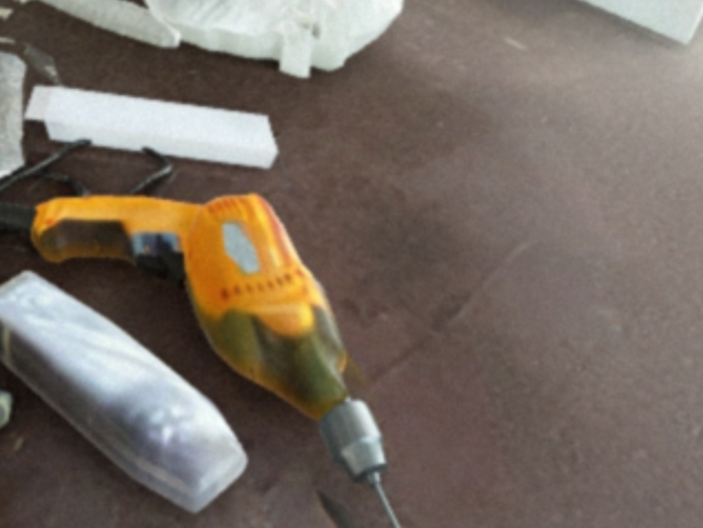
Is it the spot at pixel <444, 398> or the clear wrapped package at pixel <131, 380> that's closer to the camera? The clear wrapped package at pixel <131, 380>.
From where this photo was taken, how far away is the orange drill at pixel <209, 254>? 22.5 inches.
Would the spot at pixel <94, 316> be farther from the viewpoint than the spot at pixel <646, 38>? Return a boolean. False
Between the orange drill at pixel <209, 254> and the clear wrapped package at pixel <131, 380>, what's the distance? 4.8 inches.
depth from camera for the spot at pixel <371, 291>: 26.2 inches.
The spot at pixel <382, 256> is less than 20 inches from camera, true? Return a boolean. False
